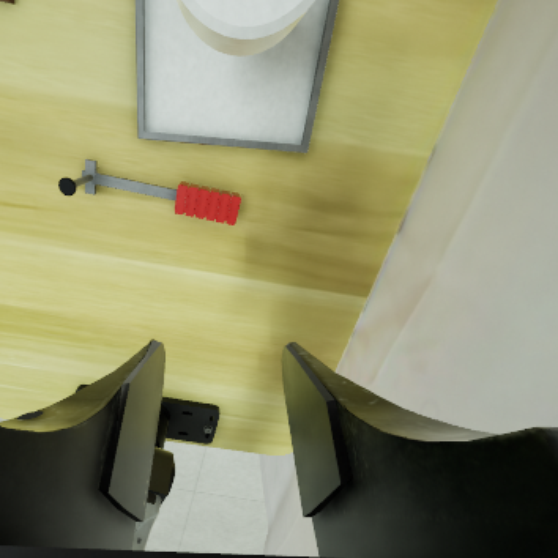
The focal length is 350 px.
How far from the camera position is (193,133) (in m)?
0.33

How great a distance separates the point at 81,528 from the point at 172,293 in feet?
1.13

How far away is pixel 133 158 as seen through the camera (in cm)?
33.3

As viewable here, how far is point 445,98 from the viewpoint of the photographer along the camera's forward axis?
14.64 inches

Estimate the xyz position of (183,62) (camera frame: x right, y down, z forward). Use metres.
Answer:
(-0.087, -0.168, 0.312)

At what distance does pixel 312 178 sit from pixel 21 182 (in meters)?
0.28

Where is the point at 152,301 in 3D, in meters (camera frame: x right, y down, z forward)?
(-0.153, 0.032, 0.384)

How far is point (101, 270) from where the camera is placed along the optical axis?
36.1 cm

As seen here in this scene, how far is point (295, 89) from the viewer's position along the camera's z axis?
336 mm

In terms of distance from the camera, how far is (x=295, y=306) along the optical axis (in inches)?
16.46

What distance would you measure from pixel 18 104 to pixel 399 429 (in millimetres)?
390

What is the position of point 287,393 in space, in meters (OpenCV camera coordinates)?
(0.001, 0.047, 0.134)

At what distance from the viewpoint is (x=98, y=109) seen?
315 mm

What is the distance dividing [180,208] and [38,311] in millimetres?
217

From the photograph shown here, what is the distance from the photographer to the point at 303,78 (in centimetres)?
33.5

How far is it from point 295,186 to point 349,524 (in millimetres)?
324

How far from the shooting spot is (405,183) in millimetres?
391
